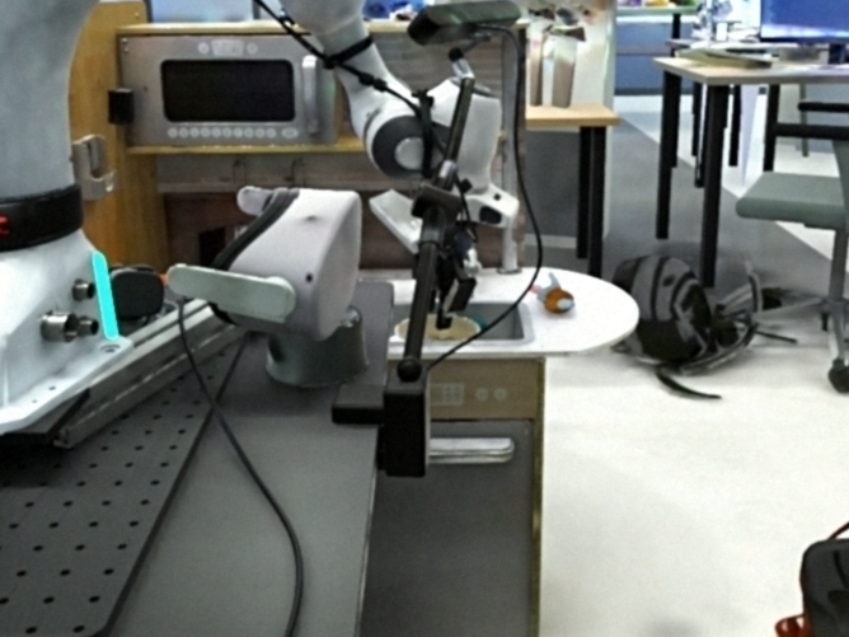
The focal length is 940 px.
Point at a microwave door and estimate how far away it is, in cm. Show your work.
Pixel: (202, 104)
Edges: (228, 35), (228, 145)
Size in the image = 145 - 35 = 110 px
True size ≈ 16.3 cm
Distance from the camera = focal length × true size / size in the image = 940 × 16.3 / 110 = 139.3 cm
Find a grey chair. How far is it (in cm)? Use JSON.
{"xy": [843, 204], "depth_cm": 248.7}
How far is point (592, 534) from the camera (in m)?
1.846
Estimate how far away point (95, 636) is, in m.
0.501
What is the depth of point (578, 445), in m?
2.202
